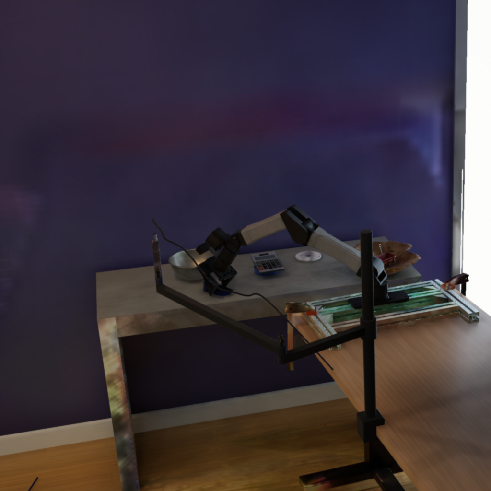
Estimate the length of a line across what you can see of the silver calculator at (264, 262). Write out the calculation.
Physical size ≈ 10.3 cm
Opposite edges: (254, 264), (279, 260)
Size in pixels = √((279 − 254)² + (264 − 260)²) = 25 px
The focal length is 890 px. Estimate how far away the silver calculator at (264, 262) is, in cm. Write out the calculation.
Distance from the camera = focal length × physical size ÷ size in pixels = 890 × 10.3 ÷ 25 = 366.7 cm
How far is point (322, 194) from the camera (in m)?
3.644
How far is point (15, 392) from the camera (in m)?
3.675
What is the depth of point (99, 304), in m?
3.266
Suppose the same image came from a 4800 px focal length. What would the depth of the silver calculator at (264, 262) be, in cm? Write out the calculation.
Distance from the camera = focal length × physical size ÷ size in pixels = 4800 × 10.3 ÷ 25 = 1977.6 cm
